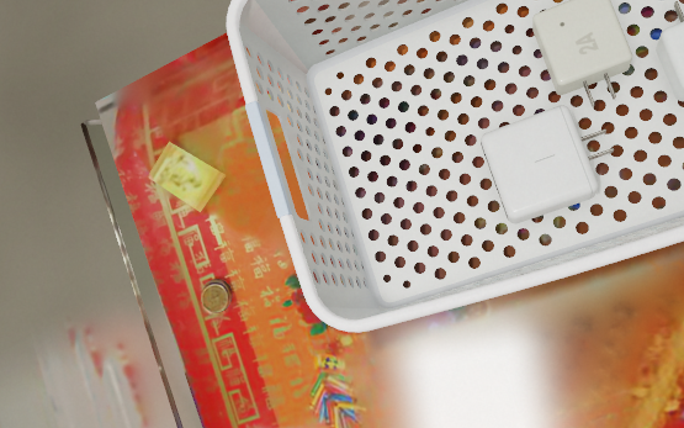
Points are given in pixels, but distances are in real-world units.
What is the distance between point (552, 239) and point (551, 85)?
9.8 cm

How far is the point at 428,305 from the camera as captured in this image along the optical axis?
392 millimetres

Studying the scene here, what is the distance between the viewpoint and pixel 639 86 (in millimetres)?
496

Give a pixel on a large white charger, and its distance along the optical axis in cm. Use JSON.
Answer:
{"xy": [533, 176], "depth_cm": 47.5}

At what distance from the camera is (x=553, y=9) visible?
0.49 m

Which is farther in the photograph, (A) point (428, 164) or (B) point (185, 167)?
(B) point (185, 167)

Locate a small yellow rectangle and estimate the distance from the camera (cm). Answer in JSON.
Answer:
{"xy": [184, 180], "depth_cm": 57.5}

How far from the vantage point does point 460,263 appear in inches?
19.84

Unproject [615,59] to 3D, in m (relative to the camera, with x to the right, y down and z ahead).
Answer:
(0.161, -0.091, 0.478)

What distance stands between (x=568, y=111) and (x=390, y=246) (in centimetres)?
13.8

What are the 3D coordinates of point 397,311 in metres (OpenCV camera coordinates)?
(0.028, 0.050, 0.396)

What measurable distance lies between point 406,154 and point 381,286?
0.09 m

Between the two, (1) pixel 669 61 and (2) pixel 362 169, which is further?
(2) pixel 362 169

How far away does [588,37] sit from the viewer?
1.589 feet

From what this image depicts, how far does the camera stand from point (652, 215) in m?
0.48

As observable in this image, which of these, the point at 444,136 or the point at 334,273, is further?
the point at 444,136

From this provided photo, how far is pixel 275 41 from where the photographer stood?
1.637 feet

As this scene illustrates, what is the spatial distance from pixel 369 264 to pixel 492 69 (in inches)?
5.90

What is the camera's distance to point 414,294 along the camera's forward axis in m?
0.51
